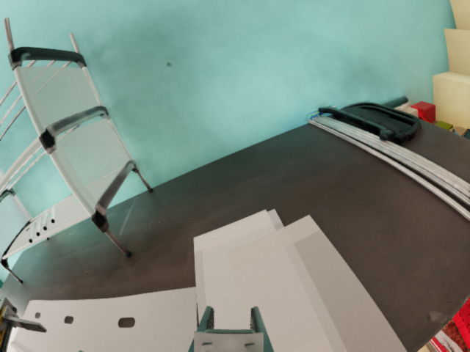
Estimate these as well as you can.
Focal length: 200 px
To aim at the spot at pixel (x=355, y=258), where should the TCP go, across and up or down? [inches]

I'd say 6.1 inches right and 1.3 inches up.

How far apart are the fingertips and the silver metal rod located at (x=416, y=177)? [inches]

The gap is 13.9 inches.

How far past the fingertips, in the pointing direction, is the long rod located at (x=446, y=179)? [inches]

1.5 inches.

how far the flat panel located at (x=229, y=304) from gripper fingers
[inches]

2.9 inches in a straight line.

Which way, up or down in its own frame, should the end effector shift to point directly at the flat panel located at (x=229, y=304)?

It's down in the gripper's frame.

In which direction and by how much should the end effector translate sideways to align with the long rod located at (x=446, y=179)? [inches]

Should be 14.3 inches right.

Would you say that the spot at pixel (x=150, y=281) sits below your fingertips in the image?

No.

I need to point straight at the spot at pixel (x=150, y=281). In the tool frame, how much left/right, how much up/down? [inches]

Move the gripper 5.7 inches left and 1.2 inches down.

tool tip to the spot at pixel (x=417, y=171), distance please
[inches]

15.2 inches from the fingertips.

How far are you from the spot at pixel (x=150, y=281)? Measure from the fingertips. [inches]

About 8.2 inches.

